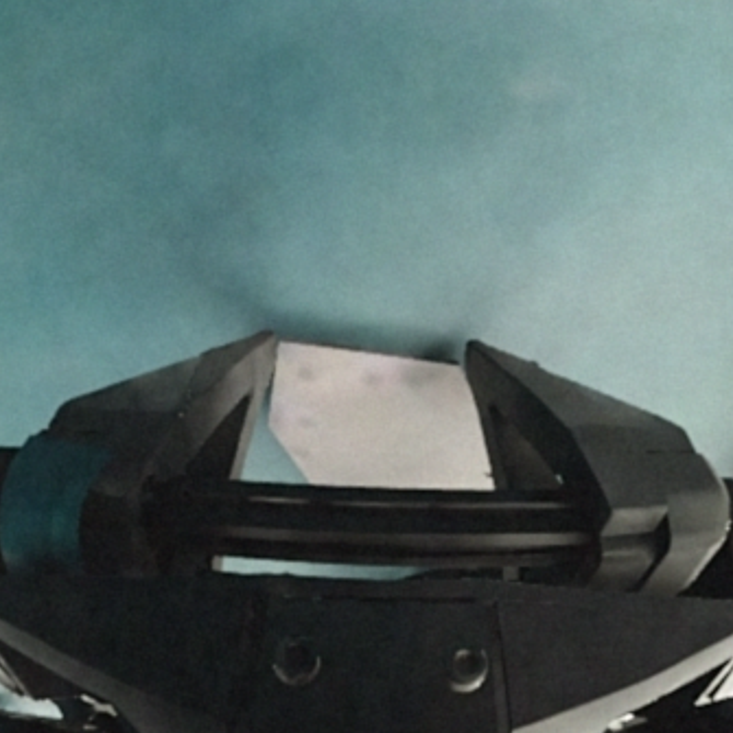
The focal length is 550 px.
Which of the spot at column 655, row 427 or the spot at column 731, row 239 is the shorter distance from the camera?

the spot at column 655, row 427

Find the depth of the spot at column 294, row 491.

8.9 cm

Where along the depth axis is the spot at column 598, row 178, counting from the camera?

13.7 cm

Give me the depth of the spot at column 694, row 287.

15.6 cm

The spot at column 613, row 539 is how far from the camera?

8.0 cm

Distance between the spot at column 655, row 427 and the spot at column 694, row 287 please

9.1 cm

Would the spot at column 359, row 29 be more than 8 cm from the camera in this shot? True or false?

true

